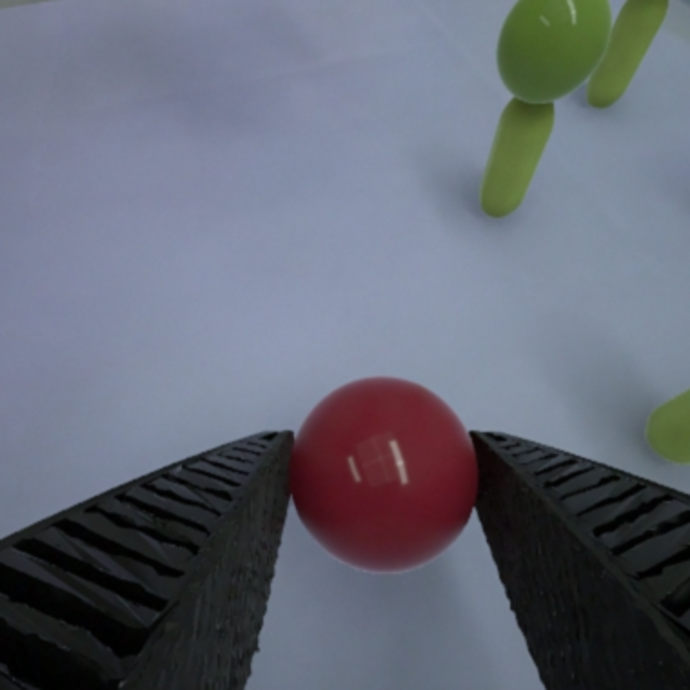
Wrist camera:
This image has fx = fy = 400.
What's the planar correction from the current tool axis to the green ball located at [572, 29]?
Needs 2.4 in right and 3.9 in up to point at the green ball located at [572, 29].
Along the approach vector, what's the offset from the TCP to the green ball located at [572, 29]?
That'd be 2.7 in.
